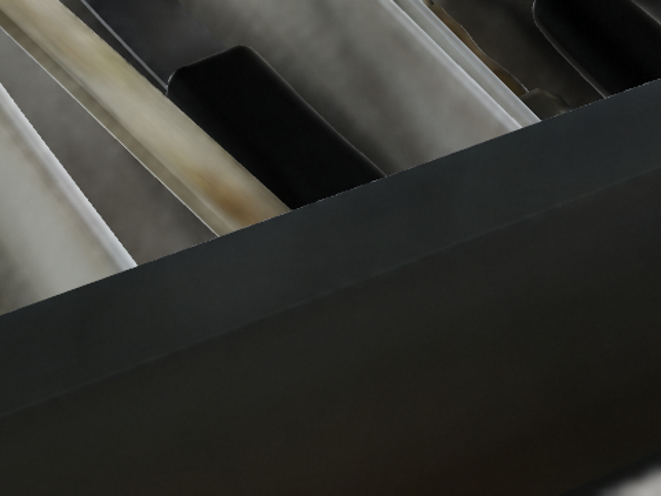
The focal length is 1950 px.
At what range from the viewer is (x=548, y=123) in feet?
1.03

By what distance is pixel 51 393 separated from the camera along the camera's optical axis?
0.27 m

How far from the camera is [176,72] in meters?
0.47

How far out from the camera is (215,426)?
11.35 inches

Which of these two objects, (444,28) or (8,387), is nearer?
(8,387)

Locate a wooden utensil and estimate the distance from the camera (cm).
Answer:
(94, 87), 43.8 cm

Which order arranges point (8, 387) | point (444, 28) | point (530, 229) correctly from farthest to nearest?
point (444, 28), point (530, 229), point (8, 387)

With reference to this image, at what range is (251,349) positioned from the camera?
0.924 ft

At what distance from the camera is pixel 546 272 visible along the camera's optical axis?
0.31 metres

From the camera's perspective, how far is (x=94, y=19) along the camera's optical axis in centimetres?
51.8

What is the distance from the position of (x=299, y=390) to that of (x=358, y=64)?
18.4cm

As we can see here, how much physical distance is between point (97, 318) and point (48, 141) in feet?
0.69

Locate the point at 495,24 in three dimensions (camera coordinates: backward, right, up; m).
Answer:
(-0.518, 0.044, 0.059)

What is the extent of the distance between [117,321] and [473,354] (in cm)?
6.2

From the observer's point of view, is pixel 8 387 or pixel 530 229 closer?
pixel 8 387

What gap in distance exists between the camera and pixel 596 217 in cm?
30.5

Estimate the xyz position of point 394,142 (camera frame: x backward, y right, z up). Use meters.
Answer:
(-0.459, 0.015, 0.025)

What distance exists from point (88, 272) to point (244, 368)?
0.12m
